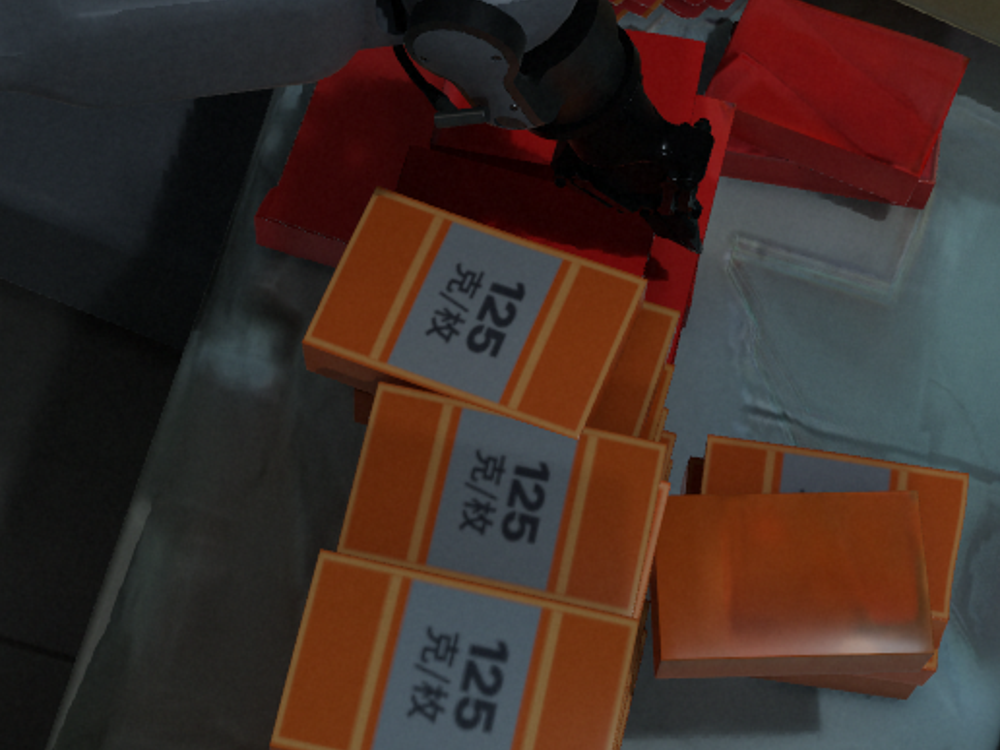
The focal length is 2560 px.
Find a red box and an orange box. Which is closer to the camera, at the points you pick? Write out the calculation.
Red box: at (847, 105), depth: about 170.0 cm
Orange box: at (497, 349), depth: about 133.7 cm
Compare the depths: 133.7 < 170.0
Closer: orange box
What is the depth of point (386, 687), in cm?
117.7
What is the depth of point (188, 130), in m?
2.16
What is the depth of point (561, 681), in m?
1.18
